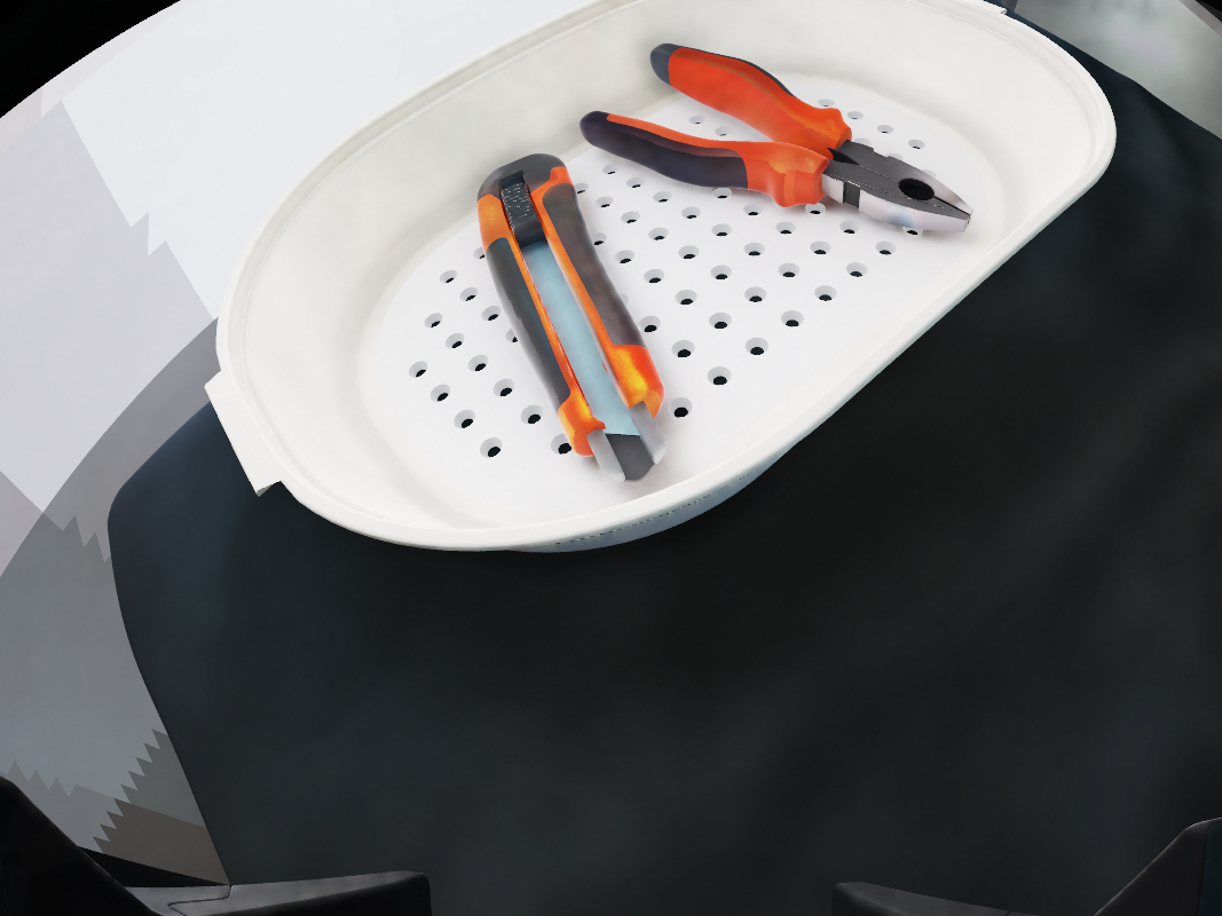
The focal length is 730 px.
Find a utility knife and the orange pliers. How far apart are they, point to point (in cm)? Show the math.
Utility knife: at (598, 420), depth ≈ 19.1 cm
Orange pliers: at (744, 89), depth ≈ 24.6 cm
Difference in the image plane ≈ 15.2 cm
Depth difference = 24.6 - 19.1 = 5.5 cm
Total distance = √(difference in the image plane² + depth difference²) = √(15.2² + 5.5²) = 16.2 cm
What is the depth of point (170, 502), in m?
0.227
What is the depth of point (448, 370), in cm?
22.8
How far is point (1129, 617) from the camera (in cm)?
17.0
